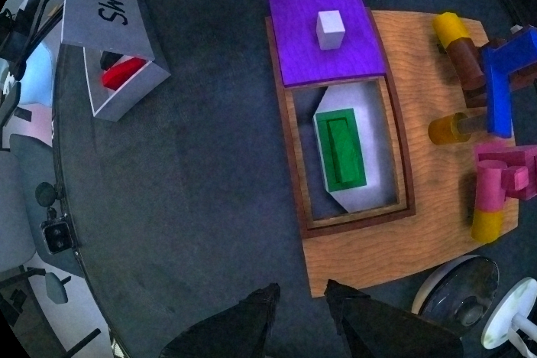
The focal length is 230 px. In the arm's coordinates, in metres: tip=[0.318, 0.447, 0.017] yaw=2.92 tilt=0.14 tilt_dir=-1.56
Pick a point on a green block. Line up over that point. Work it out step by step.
Green block: at (346, 149)
Spot straight below the gripper: (301, 237)
Offset right in the image: about 0.033 m
Offset up in the image: about 0.077 m
Image right, in the arm's axes = (cos(yaw), sin(yaw)) = (cos(2.92), sin(2.92)) = (-0.976, 0.220)
Image up, in the arm's axes = (-sin(yaw), cos(yaw)) = (-0.220, -0.976)
Move = offset right * image right + offset up * image up = 0.033 * (-0.976, 0.220) + 0.077 * (-0.220, -0.976) = (-0.049, -0.068) m
Goal = tip + move = (0.318, 0.447) + (-0.049, -0.068) = (0.269, 0.379) m
Length of the move = sqrt((-0.049)^2 + (-0.068)^2) = 0.084 m
Lined up before the move (within 0.02 m)? 0.084 >= 0.02, so no
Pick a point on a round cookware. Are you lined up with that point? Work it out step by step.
Round cookware: at (459, 297)
Spot straight below the gripper: (301, 237)
Offset right in the image: about 0.154 m
Offset up in the image: about -0.064 m
Image right, in the arm's axes = (cos(yaw), sin(yaw)) = (cos(2.92), sin(2.92)) = (-0.976, 0.220)
Image up, in the arm's axes = (-sin(yaw), cos(yaw)) = (-0.220, -0.976)
Move = offset right * image right + offset up * image up = 0.154 * (-0.976, 0.220) + (-0.064) * (-0.220, -0.976) = (-0.136, 0.096) m
Goal = tip + move = (0.318, 0.447) + (-0.136, 0.096) = (0.182, 0.543) m
Length of the move = sqrt((-0.136)^2 + 0.096^2) = 0.166 m
Lined up (within 0.02 m)? 0.166 >= 0.02, so no
